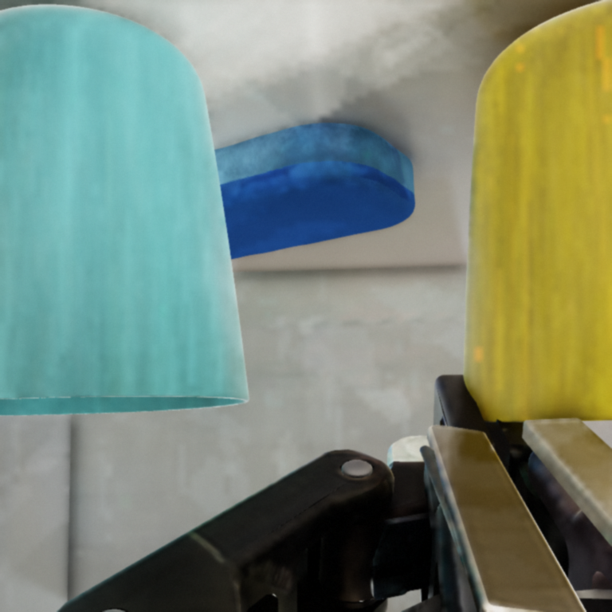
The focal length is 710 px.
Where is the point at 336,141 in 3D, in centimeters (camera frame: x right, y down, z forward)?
(0.9, -4.9, 21.1)

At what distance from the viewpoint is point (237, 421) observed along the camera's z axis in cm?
38.5

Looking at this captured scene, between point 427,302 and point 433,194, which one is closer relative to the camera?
point 433,194

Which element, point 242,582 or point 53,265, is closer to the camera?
point 242,582

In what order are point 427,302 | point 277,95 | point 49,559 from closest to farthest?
point 277,95 → point 49,559 → point 427,302

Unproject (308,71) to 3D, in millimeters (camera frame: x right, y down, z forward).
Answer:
(1, -60, 181)

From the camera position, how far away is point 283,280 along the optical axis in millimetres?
400

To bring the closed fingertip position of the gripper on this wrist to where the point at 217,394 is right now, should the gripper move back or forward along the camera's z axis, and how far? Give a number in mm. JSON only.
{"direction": "back", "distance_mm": 27}

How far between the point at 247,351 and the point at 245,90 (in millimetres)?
219

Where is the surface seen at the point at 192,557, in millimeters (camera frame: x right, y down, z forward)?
(-15, 33, 92)

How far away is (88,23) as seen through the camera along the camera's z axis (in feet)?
0.47

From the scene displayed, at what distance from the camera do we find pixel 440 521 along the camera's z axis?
0.09m

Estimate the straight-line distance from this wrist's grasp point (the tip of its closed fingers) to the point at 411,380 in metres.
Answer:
0.23

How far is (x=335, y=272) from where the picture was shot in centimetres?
40.2

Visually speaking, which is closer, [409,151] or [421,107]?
[421,107]

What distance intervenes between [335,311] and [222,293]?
25.1 cm

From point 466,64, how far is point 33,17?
10.4cm

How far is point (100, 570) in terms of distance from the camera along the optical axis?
0.37m

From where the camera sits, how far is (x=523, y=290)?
135mm

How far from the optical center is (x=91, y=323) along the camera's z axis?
0.408ft

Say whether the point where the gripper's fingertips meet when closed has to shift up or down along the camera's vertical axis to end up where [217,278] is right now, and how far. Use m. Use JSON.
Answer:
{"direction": "up", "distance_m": 0.031}

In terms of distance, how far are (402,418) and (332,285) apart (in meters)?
0.08

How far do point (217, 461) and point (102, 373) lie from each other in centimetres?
26.8

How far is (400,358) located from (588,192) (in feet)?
0.89

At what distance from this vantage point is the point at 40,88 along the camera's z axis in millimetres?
135

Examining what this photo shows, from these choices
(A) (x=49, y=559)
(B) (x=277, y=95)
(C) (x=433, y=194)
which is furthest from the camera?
(A) (x=49, y=559)

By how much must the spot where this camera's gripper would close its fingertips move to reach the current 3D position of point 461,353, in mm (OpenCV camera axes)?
(50, 2, 231)
